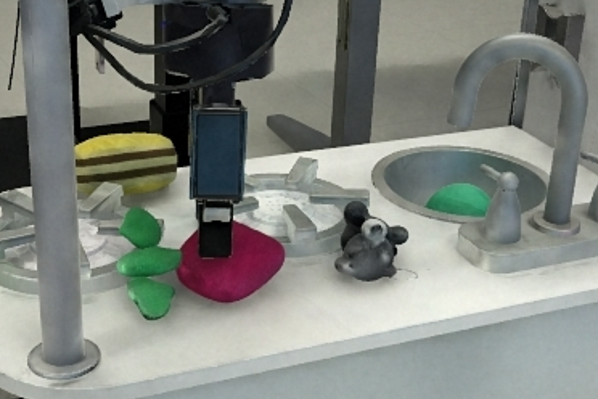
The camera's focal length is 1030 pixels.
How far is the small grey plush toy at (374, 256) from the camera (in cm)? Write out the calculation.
Real span ≈ 4.4 cm
Opposite edges: (370, 281), (381, 220)
Span in pixels = √((381 - 370)² + (281 - 220)²) = 62 px
Distance = focal length × real span / span in pixels = 1030 × 4.4 / 62 = 73.1 cm
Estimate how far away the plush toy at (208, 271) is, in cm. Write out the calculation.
Real span ≈ 10.4 cm
Opposite edges: (119, 260), (269, 280)
Span in pixels = √((269 - 119)² + (280 - 260)²) = 151 px
Distance = focal length × real span / span in pixels = 1030 × 10.4 / 151 = 70.9 cm
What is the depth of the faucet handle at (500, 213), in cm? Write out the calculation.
Real span ≈ 5.4 cm
Opposite edges: (499, 172), (502, 244)
Span in pixels = √((502 - 499)² + (244 - 172)²) = 72 px
Distance = focal length × real span / span in pixels = 1030 × 5.4 / 72 = 77.2 cm
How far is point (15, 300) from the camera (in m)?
0.702
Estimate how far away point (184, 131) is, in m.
1.184
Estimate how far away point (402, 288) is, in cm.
73.7
